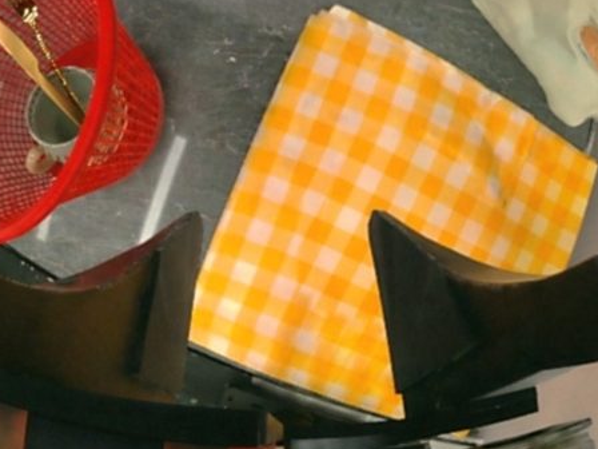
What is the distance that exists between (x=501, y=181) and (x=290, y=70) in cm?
29.6

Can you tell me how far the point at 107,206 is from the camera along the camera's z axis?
0.426 metres

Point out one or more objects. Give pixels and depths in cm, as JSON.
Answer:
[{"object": "red trash bin", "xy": [114, 40], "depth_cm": 19.5}, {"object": "golden knife", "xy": [2, 28], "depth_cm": 23.9}, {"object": "fork", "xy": [28, 11], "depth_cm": 24.4}]

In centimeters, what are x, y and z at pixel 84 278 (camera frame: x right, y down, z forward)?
(-5.0, 1.3, 7.7)

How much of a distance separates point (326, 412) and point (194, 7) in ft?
1.827

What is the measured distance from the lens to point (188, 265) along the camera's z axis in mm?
132

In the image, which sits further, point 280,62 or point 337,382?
point 337,382

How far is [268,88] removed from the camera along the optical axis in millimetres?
413

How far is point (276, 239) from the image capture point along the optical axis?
430 mm

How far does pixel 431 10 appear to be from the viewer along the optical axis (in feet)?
1.325

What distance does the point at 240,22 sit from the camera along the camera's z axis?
1.317ft

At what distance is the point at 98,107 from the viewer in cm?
19.9

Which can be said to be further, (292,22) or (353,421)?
(353,421)

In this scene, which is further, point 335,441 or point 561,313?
point 335,441

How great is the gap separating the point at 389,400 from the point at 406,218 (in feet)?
0.813

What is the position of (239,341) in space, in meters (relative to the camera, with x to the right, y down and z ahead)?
(-0.072, 0.146, 0.446)

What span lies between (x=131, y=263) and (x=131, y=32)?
17.08 inches

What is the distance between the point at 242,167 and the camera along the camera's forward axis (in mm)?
421
